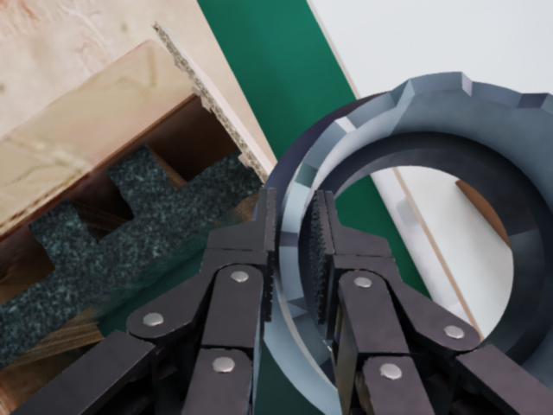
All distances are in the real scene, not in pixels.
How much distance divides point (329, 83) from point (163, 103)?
835mm

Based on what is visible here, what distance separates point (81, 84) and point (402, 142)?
449 mm

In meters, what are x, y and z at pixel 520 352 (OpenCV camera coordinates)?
(0.077, 0.045, 0.173)

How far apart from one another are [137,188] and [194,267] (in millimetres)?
121

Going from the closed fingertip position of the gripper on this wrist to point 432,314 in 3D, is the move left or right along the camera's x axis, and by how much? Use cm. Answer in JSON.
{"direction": "right", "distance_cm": 2.6}

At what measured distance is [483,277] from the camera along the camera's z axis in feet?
1.63

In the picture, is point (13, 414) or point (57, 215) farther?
point (57, 215)

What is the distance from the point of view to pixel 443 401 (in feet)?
0.34

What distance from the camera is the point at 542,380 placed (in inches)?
6.01

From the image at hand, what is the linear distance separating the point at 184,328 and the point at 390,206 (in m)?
1.10

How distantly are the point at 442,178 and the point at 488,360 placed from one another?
43.1 cm

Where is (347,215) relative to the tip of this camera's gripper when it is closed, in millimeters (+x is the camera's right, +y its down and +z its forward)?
(151, 15, 1039)

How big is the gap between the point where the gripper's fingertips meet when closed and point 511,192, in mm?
76

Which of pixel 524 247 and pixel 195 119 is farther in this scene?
pixel 195 119

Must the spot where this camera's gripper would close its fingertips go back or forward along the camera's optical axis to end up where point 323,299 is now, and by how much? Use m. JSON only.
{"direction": "back", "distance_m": 0.032}

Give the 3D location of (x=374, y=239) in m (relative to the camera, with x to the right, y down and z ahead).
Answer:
(0.024, 0.008, 0.137)

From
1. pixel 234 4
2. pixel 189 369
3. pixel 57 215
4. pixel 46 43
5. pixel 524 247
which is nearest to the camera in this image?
pixel 189 369

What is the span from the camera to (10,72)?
1.10 meters

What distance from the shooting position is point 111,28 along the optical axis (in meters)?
1.11

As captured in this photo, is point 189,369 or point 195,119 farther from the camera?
point 195,119

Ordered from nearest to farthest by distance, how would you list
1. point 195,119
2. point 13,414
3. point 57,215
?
point 13,414 → point 57,215 → point 195,119

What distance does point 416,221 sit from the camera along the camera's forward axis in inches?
42.01

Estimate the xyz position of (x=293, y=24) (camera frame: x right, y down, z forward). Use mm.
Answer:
(39, -422, 1270)

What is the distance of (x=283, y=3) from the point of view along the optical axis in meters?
1.28

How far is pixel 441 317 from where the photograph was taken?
11.0cm

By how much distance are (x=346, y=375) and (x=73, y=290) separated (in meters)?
0.39

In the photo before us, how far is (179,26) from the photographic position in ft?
3.62
